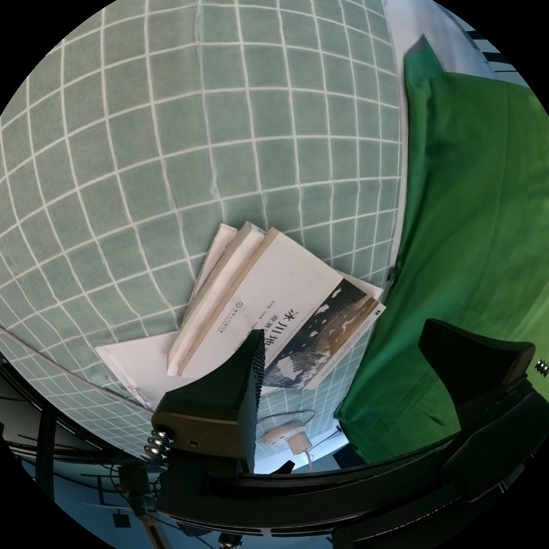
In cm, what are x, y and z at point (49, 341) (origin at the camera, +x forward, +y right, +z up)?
(15.3, -27.2, -8.1)

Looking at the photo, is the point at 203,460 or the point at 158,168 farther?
the point at 158,168

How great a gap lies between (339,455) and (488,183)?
160.7 cm

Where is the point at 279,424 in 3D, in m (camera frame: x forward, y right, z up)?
(0.497, 0.012, -0.407)

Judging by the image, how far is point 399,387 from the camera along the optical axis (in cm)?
39.1

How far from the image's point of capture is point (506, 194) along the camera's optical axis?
138 millimetres

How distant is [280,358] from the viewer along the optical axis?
10.34 inches

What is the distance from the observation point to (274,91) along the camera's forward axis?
14.1cm

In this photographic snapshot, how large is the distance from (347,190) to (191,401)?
0.780 ft

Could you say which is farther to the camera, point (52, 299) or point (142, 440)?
point (142, 440)

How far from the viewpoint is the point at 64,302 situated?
149mm

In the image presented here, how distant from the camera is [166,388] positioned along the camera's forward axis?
26.1 cm

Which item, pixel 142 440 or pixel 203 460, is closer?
pixel 203 460

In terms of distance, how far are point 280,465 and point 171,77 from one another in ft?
5.412

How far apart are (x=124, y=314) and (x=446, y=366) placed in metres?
0.271

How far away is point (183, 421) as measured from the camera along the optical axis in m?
0.039

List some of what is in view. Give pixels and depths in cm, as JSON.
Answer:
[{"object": "thick white book", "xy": [254, 237], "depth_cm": 17.9}, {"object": "white table lamp", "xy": [298, 437], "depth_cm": 51.6}]

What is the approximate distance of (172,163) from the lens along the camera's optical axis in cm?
14.4
